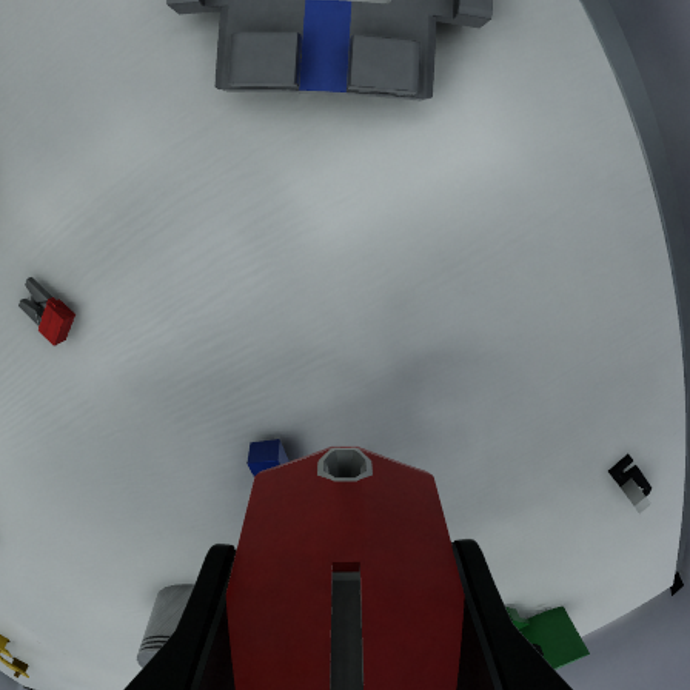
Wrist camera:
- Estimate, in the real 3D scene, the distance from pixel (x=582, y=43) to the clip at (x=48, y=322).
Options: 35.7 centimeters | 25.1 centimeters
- 25.1 centimeters
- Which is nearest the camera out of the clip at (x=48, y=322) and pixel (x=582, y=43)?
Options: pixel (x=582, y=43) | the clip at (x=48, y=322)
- pixel (x=582, y=43)
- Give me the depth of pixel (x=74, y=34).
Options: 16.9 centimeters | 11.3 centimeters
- 11.3 centimeters
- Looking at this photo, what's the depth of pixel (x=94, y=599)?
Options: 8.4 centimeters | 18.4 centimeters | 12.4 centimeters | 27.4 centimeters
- 27.4 centimeters
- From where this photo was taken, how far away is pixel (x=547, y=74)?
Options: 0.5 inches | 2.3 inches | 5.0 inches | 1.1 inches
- 5.0 inches
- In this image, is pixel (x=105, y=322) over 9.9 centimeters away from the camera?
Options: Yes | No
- Yes
